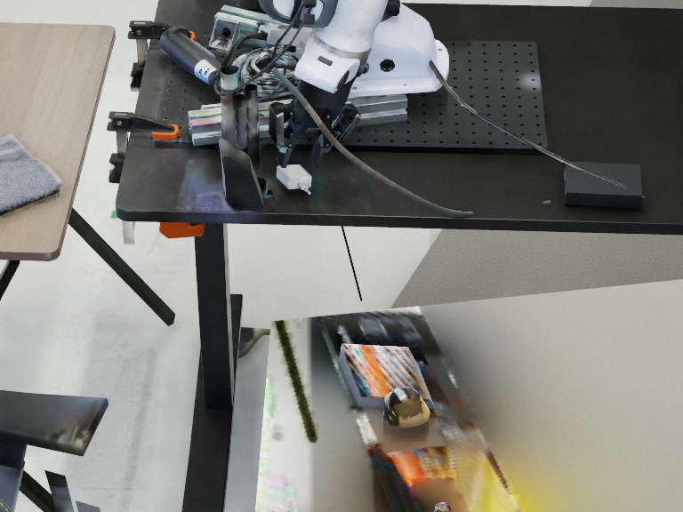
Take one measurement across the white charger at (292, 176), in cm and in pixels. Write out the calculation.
Actual span ≈ 5.7 cm
Edges: (276, 172), (311, 181)
Span in the image = √((311 - 276)² + (181 - 172)²) = 36 px
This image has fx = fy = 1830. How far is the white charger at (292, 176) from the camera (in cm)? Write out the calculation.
Distance = focal length · actual span / span in the image = 1830 · 5.7 / 36 = 289.8 cm
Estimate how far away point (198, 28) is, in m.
3.065
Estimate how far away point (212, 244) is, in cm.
306.3
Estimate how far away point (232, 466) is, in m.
3.360
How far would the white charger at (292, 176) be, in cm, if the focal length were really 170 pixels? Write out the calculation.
Distance = focal length · actual span / span in the image = 170 · 5.7 / 36 = 26.9 cm
